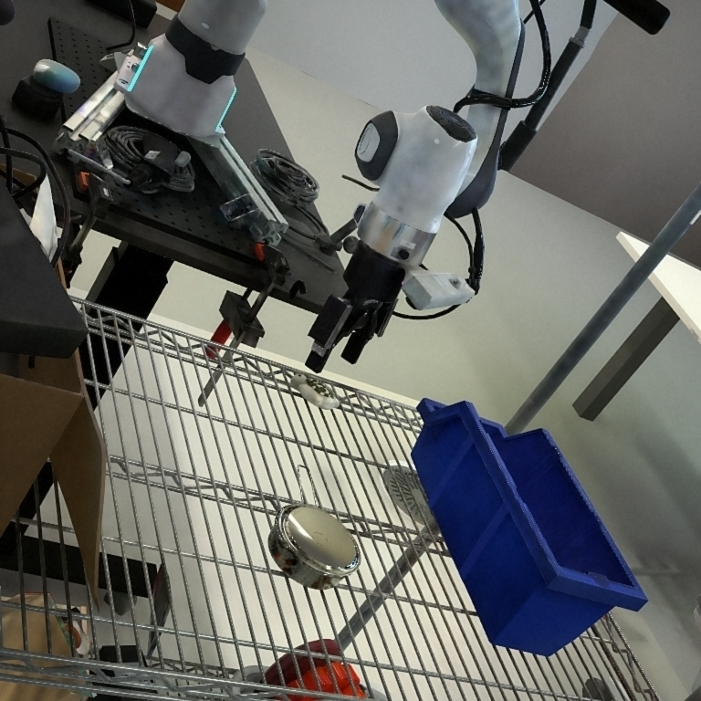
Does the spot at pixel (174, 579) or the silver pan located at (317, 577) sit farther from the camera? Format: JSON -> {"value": "spot at pixel (174, 579)"}
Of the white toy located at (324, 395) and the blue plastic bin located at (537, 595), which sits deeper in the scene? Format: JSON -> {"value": "white toy"}
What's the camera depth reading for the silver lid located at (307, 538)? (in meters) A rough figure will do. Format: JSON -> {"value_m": 1.1}
